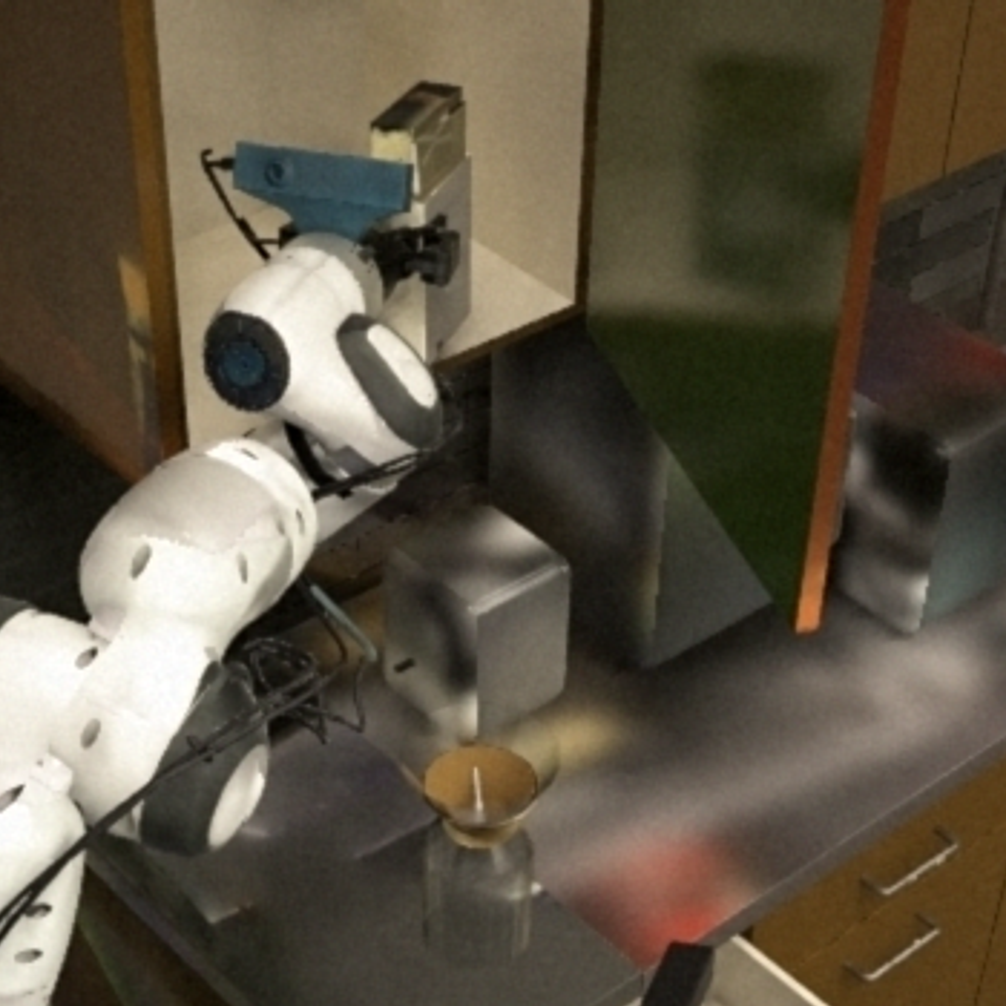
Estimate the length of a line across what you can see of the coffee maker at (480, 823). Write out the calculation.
Real span ≈ 25.6 cm
Opposite edges: (480, 701), (480, 970)
Apparent span = 970 − 701 = 269 px
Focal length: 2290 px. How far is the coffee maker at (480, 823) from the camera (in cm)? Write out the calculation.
Distance = focal length × real span / apparent span = 2290 × 25.6 / 269 = 217.9 cm
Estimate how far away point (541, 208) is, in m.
2.031
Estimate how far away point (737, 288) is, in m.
1.725
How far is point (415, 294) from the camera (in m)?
1.891
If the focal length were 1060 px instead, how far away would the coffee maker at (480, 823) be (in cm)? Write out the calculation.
Distance = focal length × real span / apparent span = 1060 × 25.6 / 269 = 100.9 cm
